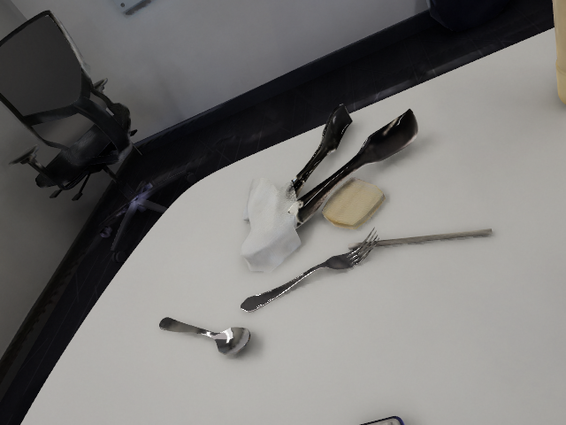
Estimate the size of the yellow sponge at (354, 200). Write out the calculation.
Actual size ≈ 7.3 cm
Endpoints: (332, 223), (372, 184)
Apparent size = √((372 − 332)² + (223 − 184)²) = 56 px
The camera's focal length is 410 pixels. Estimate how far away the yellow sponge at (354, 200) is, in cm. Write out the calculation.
Depth = focal length × actual size / apparent size = 410 × 7.3 / 56 = 53.4 cm
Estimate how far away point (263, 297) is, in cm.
48.7
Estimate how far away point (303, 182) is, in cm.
59.8
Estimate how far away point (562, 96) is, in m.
0.477
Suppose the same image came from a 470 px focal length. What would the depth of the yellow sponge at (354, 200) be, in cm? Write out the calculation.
Depth = focal length × actual size / apparent size = 470 × 7.3 / 56 = 61.3 cm
